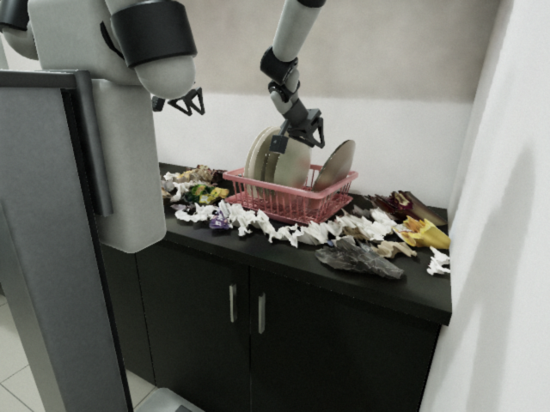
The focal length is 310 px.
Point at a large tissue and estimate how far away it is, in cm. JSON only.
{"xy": [197, 219], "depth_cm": 88.1}
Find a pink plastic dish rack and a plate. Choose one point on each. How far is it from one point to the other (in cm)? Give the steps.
Pink plastic dish rack: at (303, 192), depth ≈ 82.9 cm
Plate: at (333, 168), depth ≈ 84.9 cm
Difference in the image plane ≈ 10.6 cm
Depth difference = 84.9 − 82.9 = 2.0 cm
Straight-line distance = √(difference in the image plane² + depth difference²) = √(10.6² + 2.0²) = 10.8 cm
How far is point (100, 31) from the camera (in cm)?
41.5
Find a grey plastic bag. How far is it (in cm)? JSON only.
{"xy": [354, 255], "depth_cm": 72.2}
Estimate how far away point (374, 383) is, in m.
0.723
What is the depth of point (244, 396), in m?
0.973
